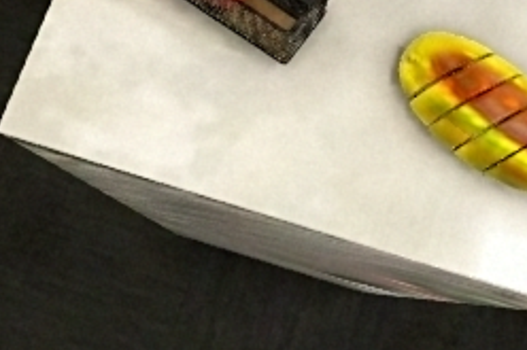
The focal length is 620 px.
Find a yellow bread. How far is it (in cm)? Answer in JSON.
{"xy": [460, 102], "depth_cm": 44.3}
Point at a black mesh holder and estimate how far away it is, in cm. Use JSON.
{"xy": [311, 15], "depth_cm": 44.7}
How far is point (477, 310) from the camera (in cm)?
146.1
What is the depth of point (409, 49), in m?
0.471
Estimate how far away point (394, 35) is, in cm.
49.0
